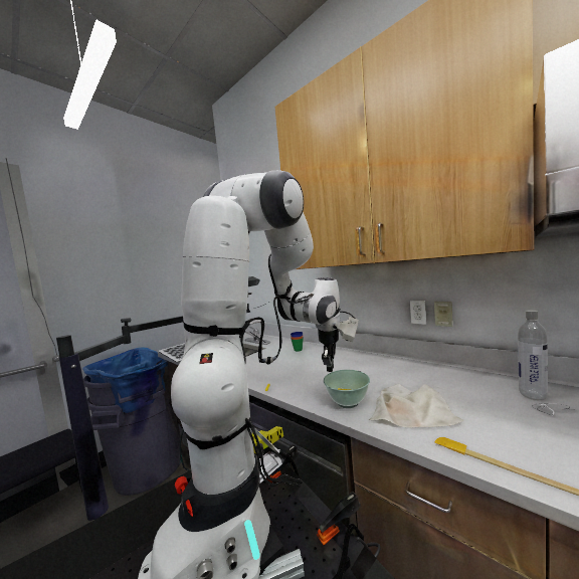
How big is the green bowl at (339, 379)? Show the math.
Actual size: about 14.2 cm
Edge pixels: (325, 389), (367, 389)
Size in the image = 367 - 325 = 42 px
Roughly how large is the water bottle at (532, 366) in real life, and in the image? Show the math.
Actual size: about 26.1 cm
Edge pixels: (532, 320), (532, 399)
Size in the image = 399 - 320 = 79 px
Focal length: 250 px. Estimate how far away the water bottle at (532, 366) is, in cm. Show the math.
Depth = focal length * actual size / size in the image = 250 * 26.1 / 79 = 82.6 cm
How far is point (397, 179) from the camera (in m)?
0.86
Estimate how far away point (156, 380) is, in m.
1.63
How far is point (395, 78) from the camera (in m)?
0.83
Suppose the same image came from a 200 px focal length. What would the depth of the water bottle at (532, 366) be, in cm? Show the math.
Depth = focal length * actual size / size in the image = 200 * 26.1 / 79 = 66.1 cm
